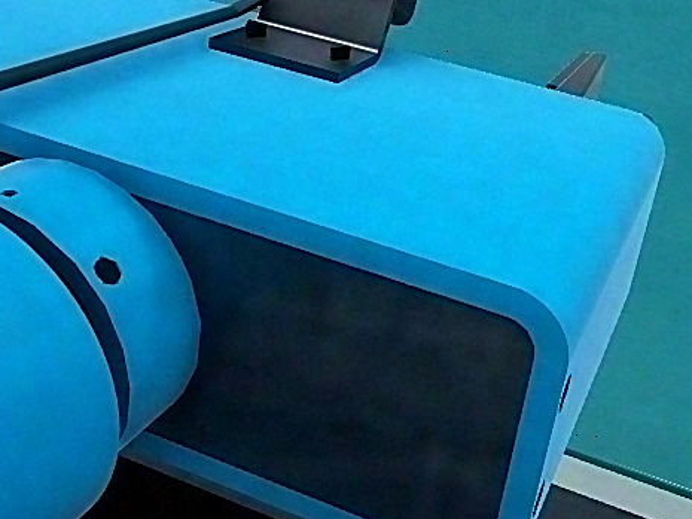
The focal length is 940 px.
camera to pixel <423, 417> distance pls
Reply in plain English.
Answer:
The z-distance from the camera to pixel <423, 417> is 12.4 cm.
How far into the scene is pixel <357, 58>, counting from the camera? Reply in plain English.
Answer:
Pixel <357, 58> is at a depth of 17.8 cm.
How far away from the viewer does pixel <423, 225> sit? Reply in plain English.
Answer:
The camera's distance to pixel <423, 225> comes out to 12.3 cm.
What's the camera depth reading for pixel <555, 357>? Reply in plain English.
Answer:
Pixel <555, 357> has a depth from the camera of 11.2 cm.
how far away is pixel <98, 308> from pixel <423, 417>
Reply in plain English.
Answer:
Measured point to point, pixel <423, 417> and pixel <98, 308> are 4.3 cm apart.
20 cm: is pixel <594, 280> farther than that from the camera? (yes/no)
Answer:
No
